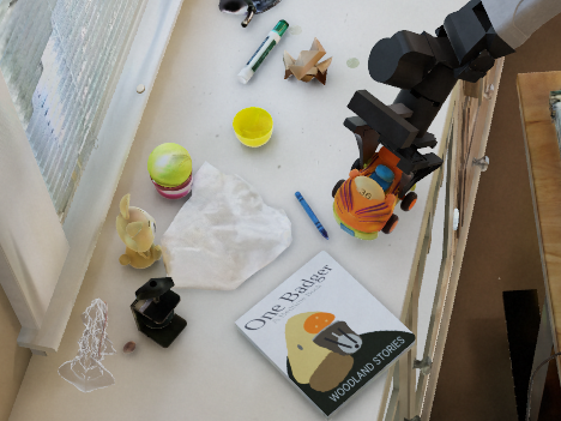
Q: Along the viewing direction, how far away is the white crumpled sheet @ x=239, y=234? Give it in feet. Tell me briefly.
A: 6.7 ft, roughly.
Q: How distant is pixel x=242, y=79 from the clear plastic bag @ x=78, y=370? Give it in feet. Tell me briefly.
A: Straight line: 1.7 ft.
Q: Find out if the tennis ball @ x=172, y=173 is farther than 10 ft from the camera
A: No.
